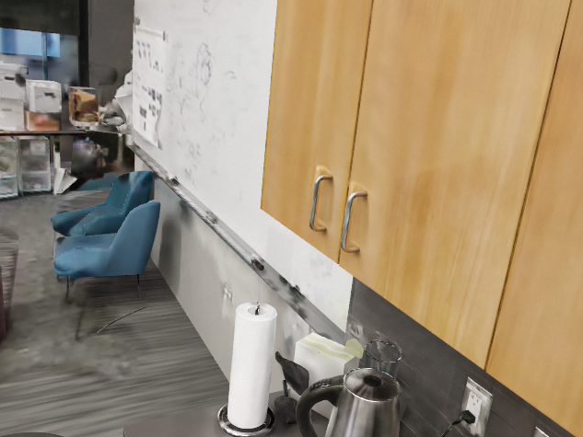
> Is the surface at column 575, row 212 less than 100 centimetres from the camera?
Yes.
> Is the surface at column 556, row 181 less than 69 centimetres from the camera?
Yes.
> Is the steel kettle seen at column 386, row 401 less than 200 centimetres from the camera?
Yes.
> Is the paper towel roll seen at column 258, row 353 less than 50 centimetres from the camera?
No.
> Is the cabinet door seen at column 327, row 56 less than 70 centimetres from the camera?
No.
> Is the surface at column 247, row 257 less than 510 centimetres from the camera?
Yes.
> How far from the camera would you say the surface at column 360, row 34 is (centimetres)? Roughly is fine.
Relative to the camera, the surface at column 360, row 34 sits at a depth of 84 centimetres.
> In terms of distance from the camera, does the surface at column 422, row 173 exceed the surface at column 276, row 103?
No.
